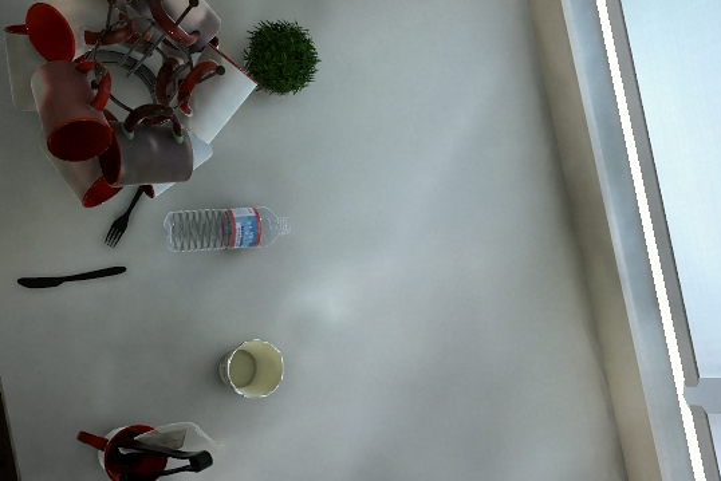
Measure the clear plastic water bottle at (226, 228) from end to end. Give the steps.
Physical size ≈ 19.9 cm
Endpoints: (163, 232), (290, 225)
Size in pixels = sqrt((290 - 163)^2 + (232 - 225)^2) = 127 px
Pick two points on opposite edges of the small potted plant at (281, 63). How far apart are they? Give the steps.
Physical size ≈ 12.3 cm
Endpoints: (279, 20), (283, 94)
Size in pixels = sqrt((283 - 279)^2 + (94 - 20)^2) = 74 px
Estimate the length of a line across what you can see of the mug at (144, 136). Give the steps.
Physical size ≈ 11.0 cm
Endpoints: (142, 104), (148, 184)
Size in pixels = sqrt((148 - 142)^2 + (184 - 104)^2) = 80 px
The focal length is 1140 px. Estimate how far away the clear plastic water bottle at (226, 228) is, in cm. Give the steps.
Depth = focal length * physical size / size in pixels = 1140 * 19.9 / 127 = 178.6 cm
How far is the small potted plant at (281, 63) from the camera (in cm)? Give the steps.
Depth = focal length * physical size / size in pixels = 1140 * 12.3 / 74 = 189.5 cm
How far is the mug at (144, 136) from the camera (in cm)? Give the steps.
Depth = focal length * physical size / size in pixels = 1140 * 11.0 / 80 = 156.8 cm
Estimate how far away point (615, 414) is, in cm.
210.5
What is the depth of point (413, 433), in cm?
193.4
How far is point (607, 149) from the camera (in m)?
2.03
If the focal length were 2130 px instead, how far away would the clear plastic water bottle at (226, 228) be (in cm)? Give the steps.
Depth = focal length * physical size / size in pixels = 2130 * 19.9 / 127 = 333.8 cm
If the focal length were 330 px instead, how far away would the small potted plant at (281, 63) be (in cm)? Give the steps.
Depth = focal length * physical size / size in pixels = 330 * 12.3 / 74 = 54.9 cm
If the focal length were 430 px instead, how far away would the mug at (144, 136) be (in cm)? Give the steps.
Depth = focal length * physical size / size in pixels = 430 * 11.0 / 80 = 59.1 cm
